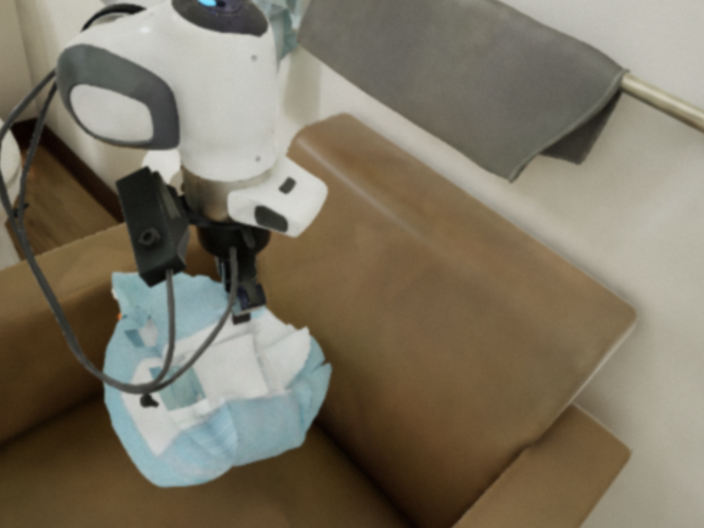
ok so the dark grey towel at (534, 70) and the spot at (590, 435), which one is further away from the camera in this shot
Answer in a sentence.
Comparing how far the dark grey towel at (534, 70) and the spot at (590, 435) are from the camera, the farther is the spot at (590, 435).

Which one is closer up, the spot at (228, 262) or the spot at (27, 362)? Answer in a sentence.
Looking at the spot at (228, 262) and the spot at (27, 362), what sits nearer the lens is the spot at (228, 262).

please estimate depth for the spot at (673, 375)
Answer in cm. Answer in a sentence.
As far as I can tell, the spot at (673, 375) is 80 centimetres from the camera.

